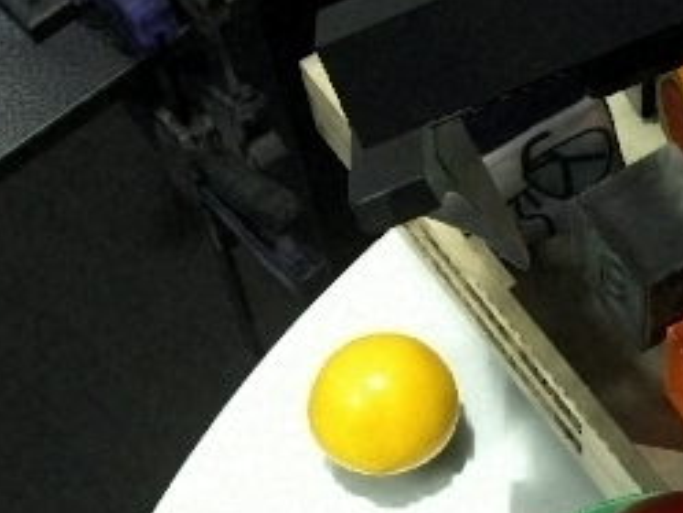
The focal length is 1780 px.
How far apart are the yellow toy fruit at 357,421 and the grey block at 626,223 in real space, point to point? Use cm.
13.8 cm
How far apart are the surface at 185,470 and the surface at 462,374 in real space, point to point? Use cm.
12.4 cm
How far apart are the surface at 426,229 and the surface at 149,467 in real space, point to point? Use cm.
89.2 cm
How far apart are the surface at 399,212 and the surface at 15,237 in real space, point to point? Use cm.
135.2 cm
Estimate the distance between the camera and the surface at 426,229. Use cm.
75.0 cm
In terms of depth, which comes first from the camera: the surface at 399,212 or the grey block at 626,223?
the surface at 399,212
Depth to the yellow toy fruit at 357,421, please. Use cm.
70.2 cm
